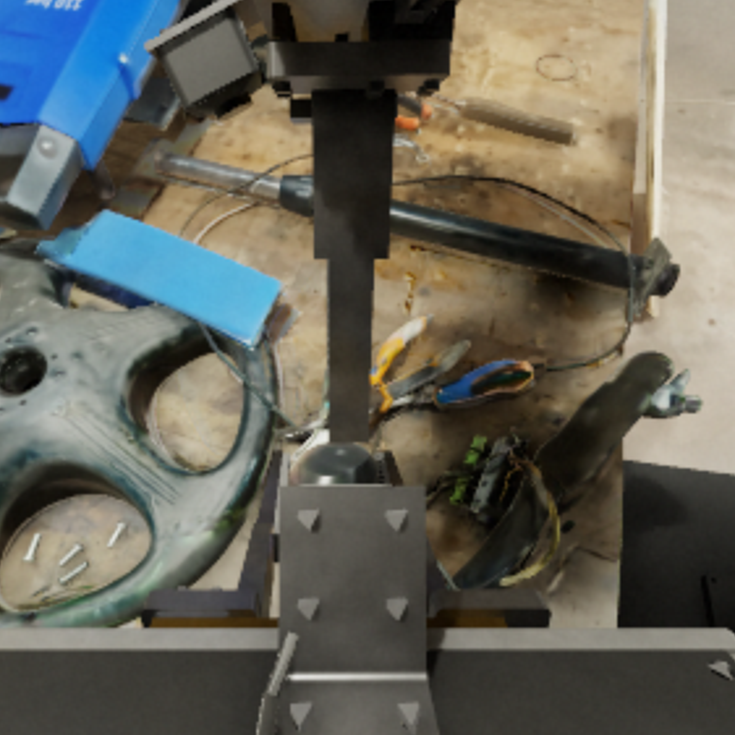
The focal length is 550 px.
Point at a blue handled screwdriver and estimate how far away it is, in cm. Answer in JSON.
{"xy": [503, 370], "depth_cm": 49.8}
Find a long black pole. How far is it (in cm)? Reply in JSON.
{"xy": [503, 241], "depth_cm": 57.3}
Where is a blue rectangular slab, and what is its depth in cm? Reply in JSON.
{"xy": [145, 255], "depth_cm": 53.7}
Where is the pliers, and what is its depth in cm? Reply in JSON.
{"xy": [451, 354], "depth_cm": 52.4}
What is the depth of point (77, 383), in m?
0.44
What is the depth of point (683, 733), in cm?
9.1
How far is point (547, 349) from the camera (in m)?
0.55
